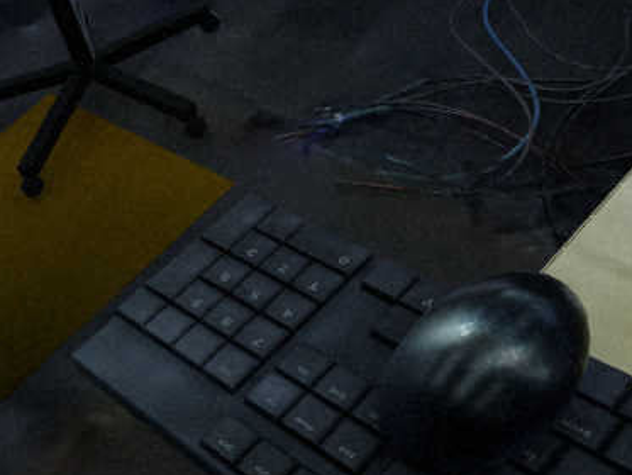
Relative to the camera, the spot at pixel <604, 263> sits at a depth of 47 cm.
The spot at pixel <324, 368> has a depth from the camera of 36 cm.
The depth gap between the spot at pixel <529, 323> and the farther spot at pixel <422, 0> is 161 cm.
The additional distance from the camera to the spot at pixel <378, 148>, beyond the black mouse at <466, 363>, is 134 cm.
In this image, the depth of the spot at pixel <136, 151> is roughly 177 cm.
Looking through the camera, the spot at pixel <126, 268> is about 155 cm away.
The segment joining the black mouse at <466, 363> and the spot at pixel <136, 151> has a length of 152 cm.
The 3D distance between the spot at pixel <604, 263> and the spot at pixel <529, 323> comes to 16 cm.
